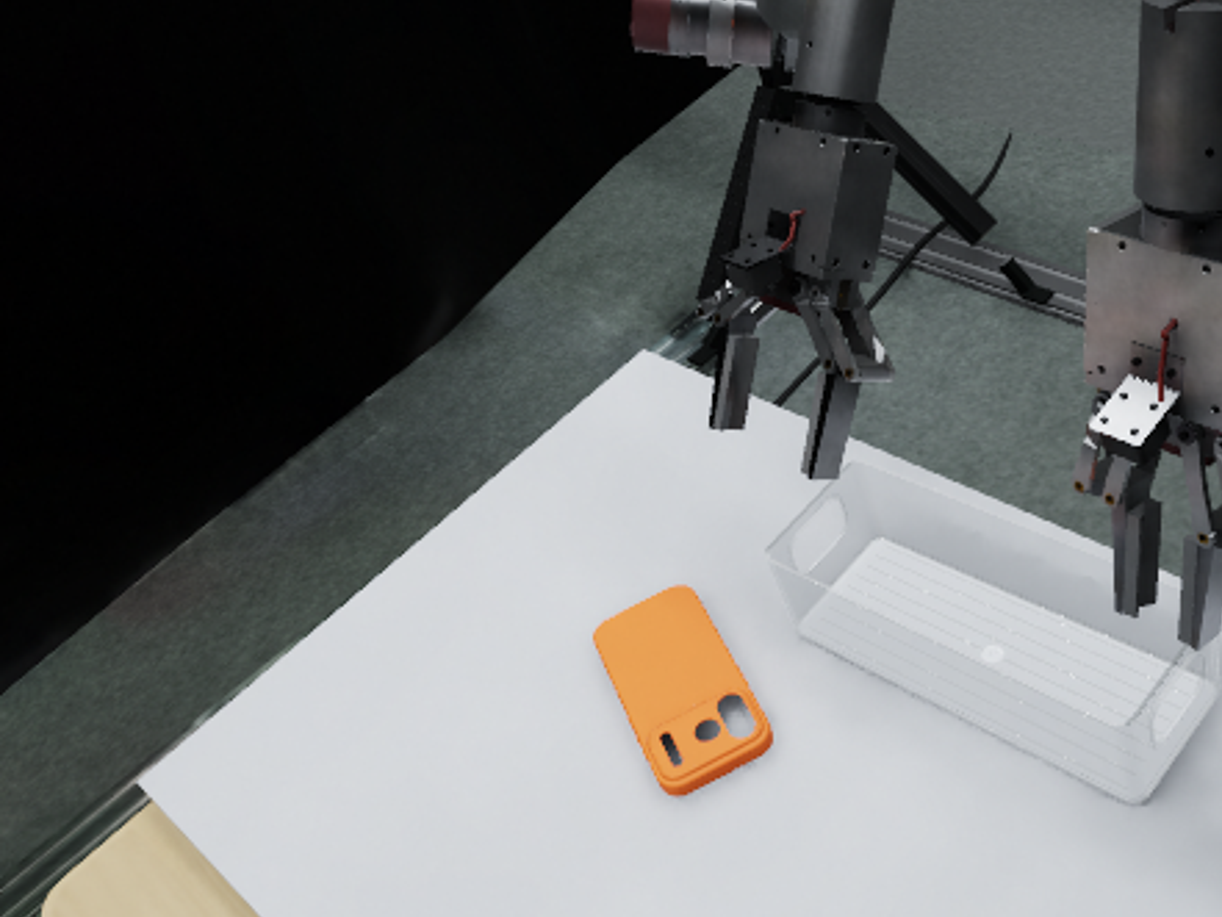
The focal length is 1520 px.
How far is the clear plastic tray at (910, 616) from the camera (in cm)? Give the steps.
Physical size ≈ 26.9 cm
Edges: (795, 515), (1202, 718)
Size in the image = sqrt((1202 - 795)^2 + (718 - 515)^2) = 455 px
Distance = focal length * physical size / size in the image = 1520 * 26.9 / 455 = 89.9 cm
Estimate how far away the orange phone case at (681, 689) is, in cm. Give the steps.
Physical size ≈ 7.7 cm
Edges: (626, 717), (736, 662)
Size in the image = sqrt((736 - 626)^2 + (717 - 662)^2) = 123 px
Distance = focal length * physical size / size in the image = 1520 * 7.7 / 123 = 95.2 cm
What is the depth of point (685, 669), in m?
0.967
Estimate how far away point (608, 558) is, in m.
1.084
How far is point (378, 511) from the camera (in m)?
2.260
